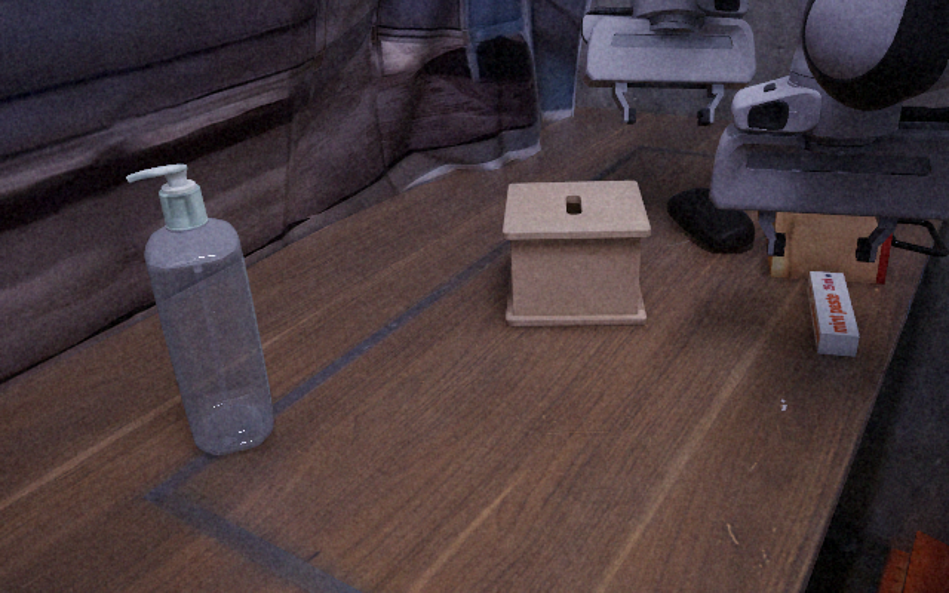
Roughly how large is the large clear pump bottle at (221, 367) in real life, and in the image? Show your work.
Physical size ≈ 19.4 cm
Endpoints: (187, 229), (242, 450)
Apparent size = √((242 - 187)² + (450 - 229)²) = 228 px
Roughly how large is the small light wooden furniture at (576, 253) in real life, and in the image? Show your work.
Physical size ≈ 13.1 cm
Endpoints: (511, 253), (640, 253)
Apparent size = 640 - 511 = 129 px
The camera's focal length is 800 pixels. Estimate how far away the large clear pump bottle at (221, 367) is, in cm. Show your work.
Distance from the camera = focal length · physical size / apparent size = 800 · 19.4 / 228 = 68.1 cm
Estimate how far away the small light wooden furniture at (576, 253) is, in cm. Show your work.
Distance from the camera = focal length · physical size / apparent size = 800 · 13.1 / 129 = 81.2 cm
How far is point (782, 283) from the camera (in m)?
0.916
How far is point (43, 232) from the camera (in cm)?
76.7
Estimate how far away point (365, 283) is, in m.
0.977
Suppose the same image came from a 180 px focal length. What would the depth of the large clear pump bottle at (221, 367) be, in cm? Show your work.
Distance from the camera = focal length · physical size / apparent size = 180 · 19.4 / 228 = 15.3 cm
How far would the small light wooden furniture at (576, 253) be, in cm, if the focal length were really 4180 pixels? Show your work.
Distance from the camera = focal length · physical size / apparent size = 4180 · 13.1 / 129 = 424.5 cm
